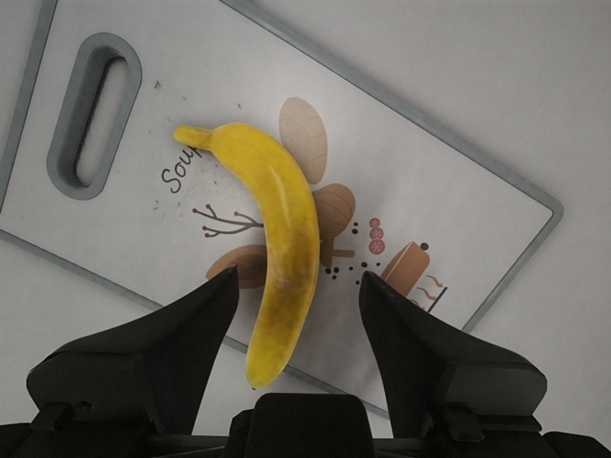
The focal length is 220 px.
Q1. The point at (305,99) from the yellow banana at (299,234), distance? Give it in m.
A1. They're about 0.090 metres apart.

Q2. how far is the point at (534,92) from the point at (366,288) in real life
Give it in m.
A2. Somewhere around 0.185 metres.

Q3. i need the depth for the yellow banana at (299,234)
Give it in m.
A3. It's roughly 0.125 metres from the lens.

Q4. does the camera sit more than 0.06 metres from the point at (305,99)
A4. Yes

Q5. What's the range from the camera to the point at (534,92)? Give it in m.
A5. Roughly 0.153 metres from the viewpoint.

